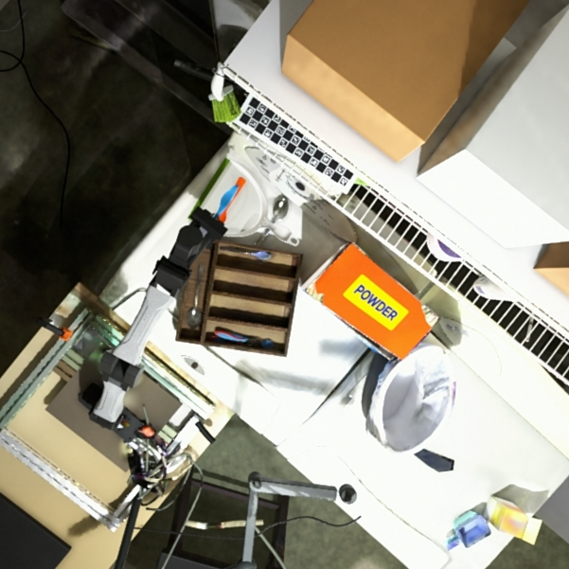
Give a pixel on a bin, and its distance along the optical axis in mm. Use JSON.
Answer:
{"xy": [396, 401], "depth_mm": 1731}

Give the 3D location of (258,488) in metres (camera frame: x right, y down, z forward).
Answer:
(-0.057, 0.454, 1.372)

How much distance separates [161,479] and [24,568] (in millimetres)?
497

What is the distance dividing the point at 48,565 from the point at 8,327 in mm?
1134

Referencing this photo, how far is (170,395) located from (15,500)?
1.837 ft

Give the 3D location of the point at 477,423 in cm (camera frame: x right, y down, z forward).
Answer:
(55.8, 40.2, 177.2)

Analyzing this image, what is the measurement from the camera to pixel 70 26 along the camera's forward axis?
2612mm

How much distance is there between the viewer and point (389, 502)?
178.6 cm

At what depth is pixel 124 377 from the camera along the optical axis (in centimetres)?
143.2

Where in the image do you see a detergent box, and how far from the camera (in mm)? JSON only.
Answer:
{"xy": [386, 334], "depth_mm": 1470}

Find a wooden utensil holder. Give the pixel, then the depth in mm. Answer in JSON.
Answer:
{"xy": [225, 303], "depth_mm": 1723}

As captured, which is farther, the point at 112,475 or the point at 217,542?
the point at 217,542

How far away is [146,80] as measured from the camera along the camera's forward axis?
2.634m

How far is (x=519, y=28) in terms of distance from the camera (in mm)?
1021

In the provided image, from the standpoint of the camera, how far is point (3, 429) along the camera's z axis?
1789 millimetres

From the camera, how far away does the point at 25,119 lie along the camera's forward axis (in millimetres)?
2606

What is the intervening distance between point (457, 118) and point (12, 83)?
217.9 centimetres

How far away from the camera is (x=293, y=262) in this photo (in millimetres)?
1733

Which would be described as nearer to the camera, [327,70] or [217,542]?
[327,70]

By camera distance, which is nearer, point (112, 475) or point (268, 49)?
point (268, 49)
